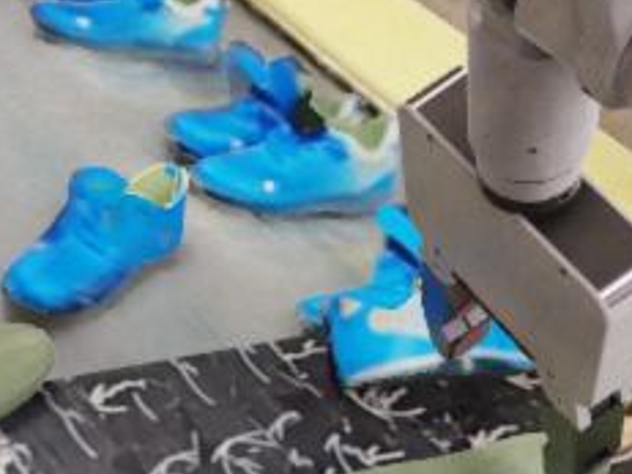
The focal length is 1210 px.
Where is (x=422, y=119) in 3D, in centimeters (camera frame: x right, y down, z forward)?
(5.1, -5.8, 62.2)

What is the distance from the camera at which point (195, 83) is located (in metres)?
1.580

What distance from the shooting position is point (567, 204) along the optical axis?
589 mm

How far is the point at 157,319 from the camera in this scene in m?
1.116

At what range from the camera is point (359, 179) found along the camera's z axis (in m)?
1.386

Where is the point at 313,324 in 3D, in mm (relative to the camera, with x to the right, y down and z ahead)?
(-4, 81, 1126)

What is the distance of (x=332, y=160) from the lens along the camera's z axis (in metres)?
1.368

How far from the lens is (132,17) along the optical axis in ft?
5.140

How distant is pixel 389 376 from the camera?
1.001 m

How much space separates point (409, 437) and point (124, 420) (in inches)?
9.42

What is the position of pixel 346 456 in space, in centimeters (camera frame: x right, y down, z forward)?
(2.3, 17.1, 95.2)

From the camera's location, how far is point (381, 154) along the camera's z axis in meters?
1.440

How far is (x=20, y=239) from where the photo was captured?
1.155 meters
